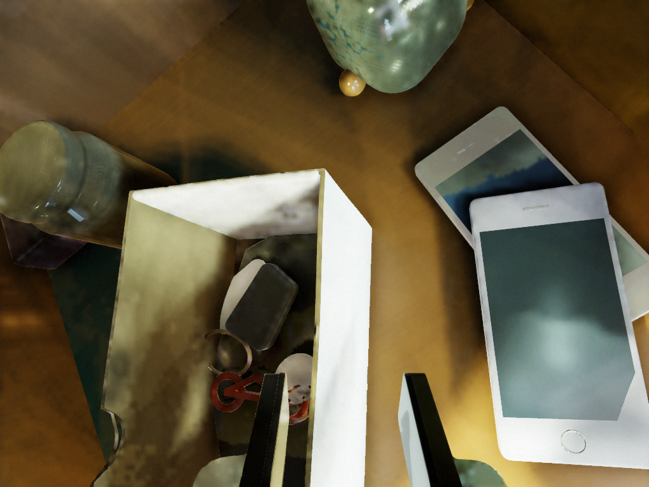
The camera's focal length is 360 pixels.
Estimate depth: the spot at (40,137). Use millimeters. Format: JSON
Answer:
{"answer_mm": 172}
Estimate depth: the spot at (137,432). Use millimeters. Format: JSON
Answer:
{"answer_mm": 143}
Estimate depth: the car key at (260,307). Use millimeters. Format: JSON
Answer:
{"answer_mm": 179}
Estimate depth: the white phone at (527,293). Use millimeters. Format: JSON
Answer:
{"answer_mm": 150}
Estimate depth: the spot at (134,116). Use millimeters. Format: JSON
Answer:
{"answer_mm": 266}
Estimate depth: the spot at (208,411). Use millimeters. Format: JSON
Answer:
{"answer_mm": 185}
